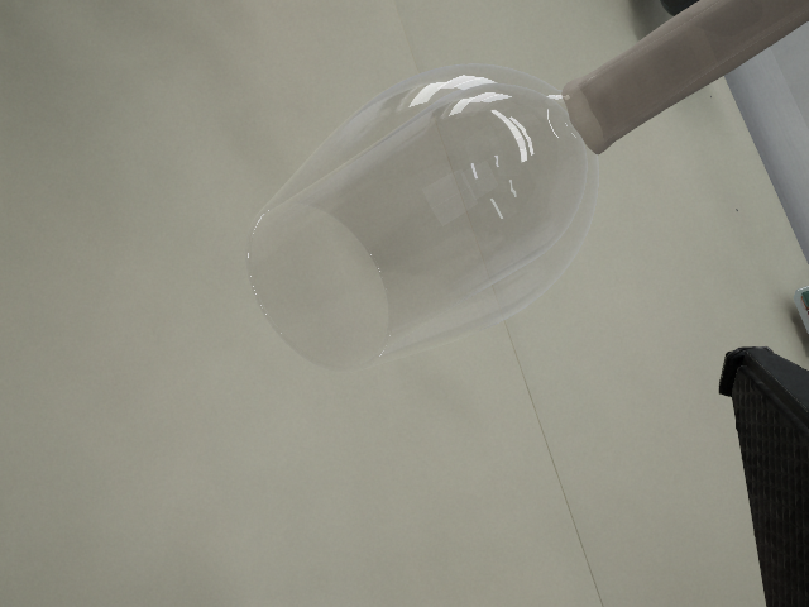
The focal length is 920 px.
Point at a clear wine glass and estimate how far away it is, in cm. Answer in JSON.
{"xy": [448, 199], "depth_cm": 21.1}
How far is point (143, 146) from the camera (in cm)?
25.0
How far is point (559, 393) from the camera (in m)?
0.35
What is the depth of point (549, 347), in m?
0.36
